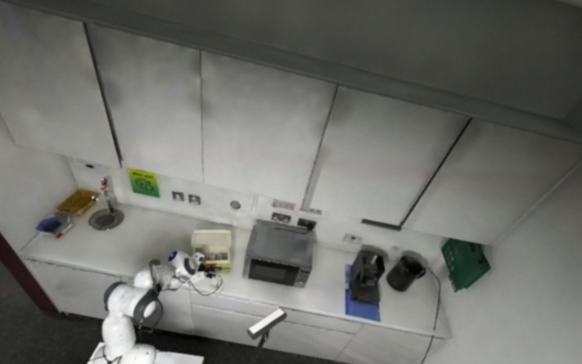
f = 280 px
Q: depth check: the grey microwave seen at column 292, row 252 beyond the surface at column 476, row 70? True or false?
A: True.
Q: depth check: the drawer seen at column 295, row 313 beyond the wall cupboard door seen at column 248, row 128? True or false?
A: True.
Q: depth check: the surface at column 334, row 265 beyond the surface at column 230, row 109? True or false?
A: True.
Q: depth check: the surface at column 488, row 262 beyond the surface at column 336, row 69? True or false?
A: True.
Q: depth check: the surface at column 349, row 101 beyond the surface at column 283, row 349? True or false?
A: False.
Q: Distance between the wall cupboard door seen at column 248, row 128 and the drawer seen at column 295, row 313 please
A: 129 cm.
